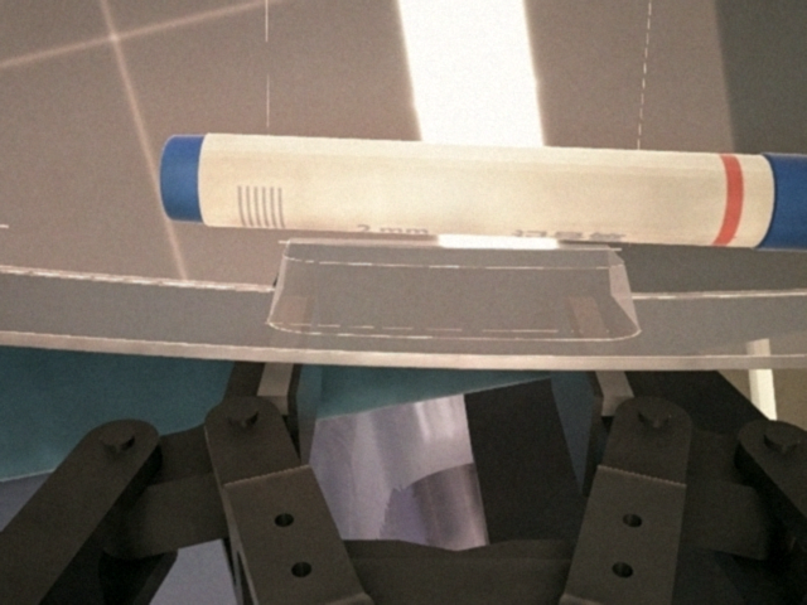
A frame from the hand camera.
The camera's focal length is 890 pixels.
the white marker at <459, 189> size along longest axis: 11.5 cm
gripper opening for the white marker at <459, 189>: 1.7 cm
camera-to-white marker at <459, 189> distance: 16.6 cm
